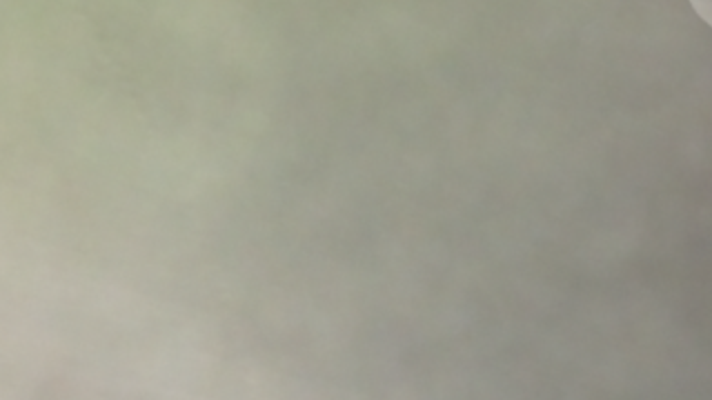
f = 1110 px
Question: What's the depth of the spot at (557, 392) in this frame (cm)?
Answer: 29.2cm

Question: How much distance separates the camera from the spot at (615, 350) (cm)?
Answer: 29.2cm

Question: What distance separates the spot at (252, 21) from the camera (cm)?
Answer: 26.0cm

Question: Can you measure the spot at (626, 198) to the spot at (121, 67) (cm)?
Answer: 13.0cm

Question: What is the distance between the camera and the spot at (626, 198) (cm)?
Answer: 28.5cm

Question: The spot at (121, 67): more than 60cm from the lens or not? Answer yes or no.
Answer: no

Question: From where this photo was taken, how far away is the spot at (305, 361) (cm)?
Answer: 27.8cm

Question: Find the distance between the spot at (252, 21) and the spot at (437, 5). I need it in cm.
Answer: 4.4cm

